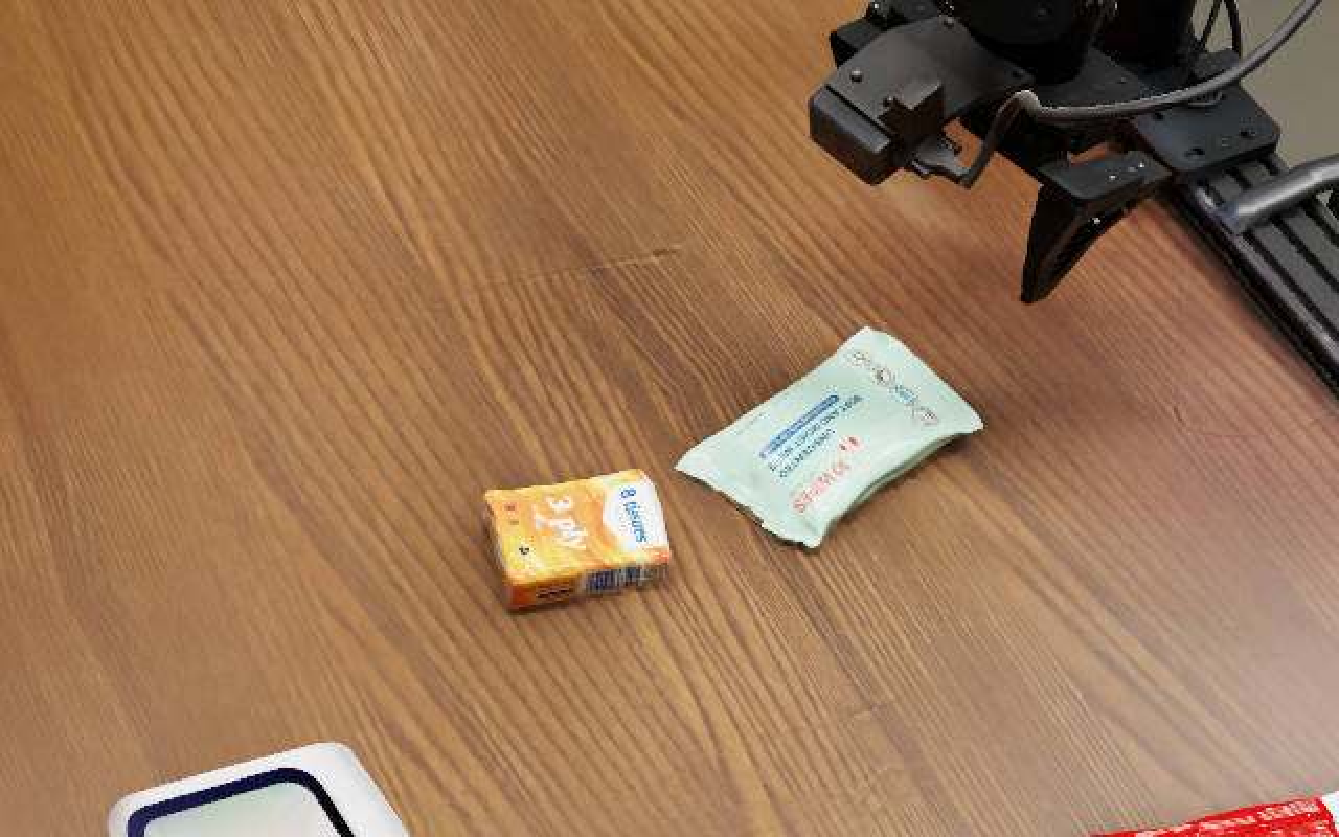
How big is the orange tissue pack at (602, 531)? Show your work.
True size ≈ 7.6 cm
Edges: (494, 550), (662, 522)
Size in the image = √((662 − 494)² + (550 − 522)²) = 170 px
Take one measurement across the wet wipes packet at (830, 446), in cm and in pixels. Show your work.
True size ≈ 6.7 cm
Edges: (788, 387), (868, 498)
Size in the image = √((868 − 788)² + (498 − 387)²) = 137 px
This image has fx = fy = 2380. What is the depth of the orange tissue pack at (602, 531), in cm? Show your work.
Depth = focal length × true size / size in the image = 2380 × 7.6 / 170 = 106.4 cm
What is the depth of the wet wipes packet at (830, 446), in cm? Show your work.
Depth = focal length × true size / size in the image = 2380 × 6.7 / 137 = 116.4 cm
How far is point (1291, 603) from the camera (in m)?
1.077
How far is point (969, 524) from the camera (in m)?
1.097
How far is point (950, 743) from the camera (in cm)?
102.0
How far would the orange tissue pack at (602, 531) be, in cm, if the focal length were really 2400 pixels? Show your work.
Depth = focal length × true size / size in the image = 2400 × 7.6 / 170 = 107.3 cm
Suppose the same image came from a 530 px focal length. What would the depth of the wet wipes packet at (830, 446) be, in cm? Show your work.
Depth = focal length × true size / size in the image = 530 × 6.7 / 137 = 25.9 cm
